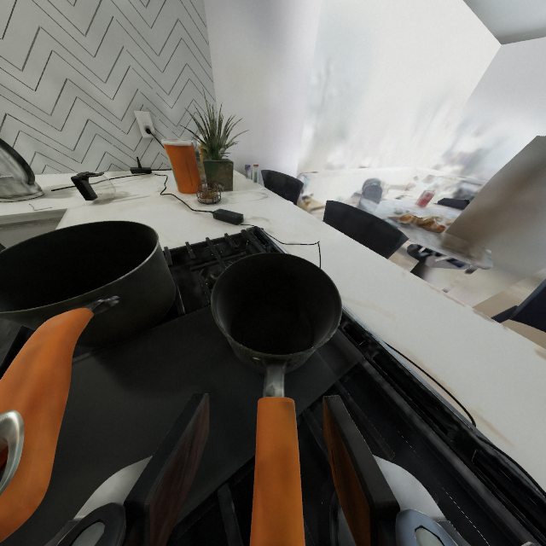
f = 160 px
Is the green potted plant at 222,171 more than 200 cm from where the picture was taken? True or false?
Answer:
False
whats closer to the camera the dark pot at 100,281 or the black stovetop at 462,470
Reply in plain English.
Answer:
Going with the black stovetop.
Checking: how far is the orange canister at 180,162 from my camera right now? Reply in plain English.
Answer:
Its depth is about 76 cm.
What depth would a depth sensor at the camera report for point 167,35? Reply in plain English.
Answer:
It's about 88 cm away.
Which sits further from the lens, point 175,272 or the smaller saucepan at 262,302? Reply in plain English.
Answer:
My answer is point 175,272.
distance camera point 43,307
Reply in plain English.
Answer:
16 cm.
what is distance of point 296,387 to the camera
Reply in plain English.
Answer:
23 cm, roughly.
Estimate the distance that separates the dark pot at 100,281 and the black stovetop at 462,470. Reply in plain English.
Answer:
Approximately 62 cm.
